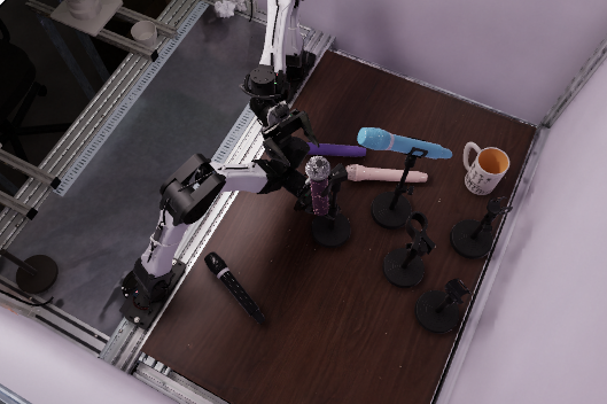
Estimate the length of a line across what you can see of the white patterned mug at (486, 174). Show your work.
Actual size: about 13.6 cm
Edge pixels: (486, 148), (486, 195)
Size in the image = 195 - 148 = 47 px
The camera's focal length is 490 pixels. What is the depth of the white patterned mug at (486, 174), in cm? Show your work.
Distance = focal length * actual size / size in the image = 490 * 13.6 / 47 = 141.8 cm
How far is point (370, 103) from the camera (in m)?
1.543
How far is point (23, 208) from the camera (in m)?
1.417
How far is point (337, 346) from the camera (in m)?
1.258
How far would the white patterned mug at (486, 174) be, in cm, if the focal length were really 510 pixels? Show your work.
Distance = focal length * actual size / size in the image = 510 * 13.6 / 47 = 147.6 cm
